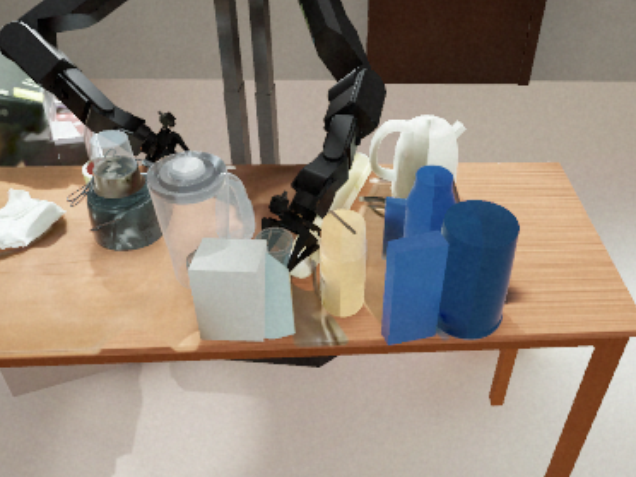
[request] what length is the light grey box at (224,262)
[m] Roughly is fine.
[reply] 0.2 metres.
[request] How much distance separates the camera from the light grey box at (224,262) (m)? Roughly is fine.
[reply] 1.1 metres.
[request] What width must the gripper clear to close on the blue carton at (418,300) (m)? Roughly is fine.
[reply] 0.1 metres.
[request] With the gripper opened to 0.05 metres, will the light grey box at (224,262) fit between the fingers?
[reply] No.
[request] How far into the scene is the crumpled tissue at (11,226), counting from the camera (m)? Roughly is fine.
[reply] 1.3 metres.
[request] Which is farther from the spot the photo was taken from, the blue carton at (418,300) or the white jug at (416,151)?
[reply] The white jug.
